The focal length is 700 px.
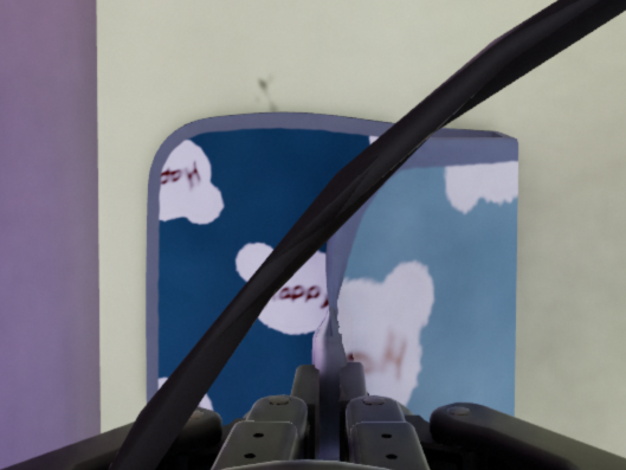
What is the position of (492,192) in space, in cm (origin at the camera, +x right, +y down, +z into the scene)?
(6.8, -1.6, 26.1)

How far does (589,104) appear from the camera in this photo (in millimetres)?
372

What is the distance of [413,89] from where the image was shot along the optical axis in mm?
390

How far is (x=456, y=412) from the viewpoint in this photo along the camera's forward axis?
5.87 inches

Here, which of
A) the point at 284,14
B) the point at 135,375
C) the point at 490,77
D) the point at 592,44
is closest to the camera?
the point at 490,77

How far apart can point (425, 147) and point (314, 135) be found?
17.9 cm

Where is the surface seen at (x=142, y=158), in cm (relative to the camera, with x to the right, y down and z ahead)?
(-10.3, -4.7, 42.7)

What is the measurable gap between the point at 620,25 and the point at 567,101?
1.90 inches

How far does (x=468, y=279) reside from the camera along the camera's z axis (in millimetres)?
251

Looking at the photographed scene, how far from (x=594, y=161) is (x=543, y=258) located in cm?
6.0

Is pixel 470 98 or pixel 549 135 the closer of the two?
pixel 470 98

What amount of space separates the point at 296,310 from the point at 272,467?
34.4 centimetres

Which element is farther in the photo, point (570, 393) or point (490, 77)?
point (570, 393)

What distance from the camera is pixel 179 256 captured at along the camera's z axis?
0.423 meters

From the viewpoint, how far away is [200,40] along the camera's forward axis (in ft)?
1.352

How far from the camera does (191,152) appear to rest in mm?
415

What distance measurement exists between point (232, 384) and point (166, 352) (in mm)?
45

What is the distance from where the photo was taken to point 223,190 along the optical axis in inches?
16.27

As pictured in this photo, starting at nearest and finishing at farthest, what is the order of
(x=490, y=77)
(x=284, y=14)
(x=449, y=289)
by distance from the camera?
(x=490, y=77) → (x=449, y=289) → (x=284, y=14)

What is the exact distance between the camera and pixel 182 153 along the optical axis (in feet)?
1.365

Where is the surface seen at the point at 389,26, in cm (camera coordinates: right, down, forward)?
(4.4, -11.8, 38.9)

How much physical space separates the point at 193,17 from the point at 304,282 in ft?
0.557

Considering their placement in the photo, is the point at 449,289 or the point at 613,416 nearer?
the point at 449,289
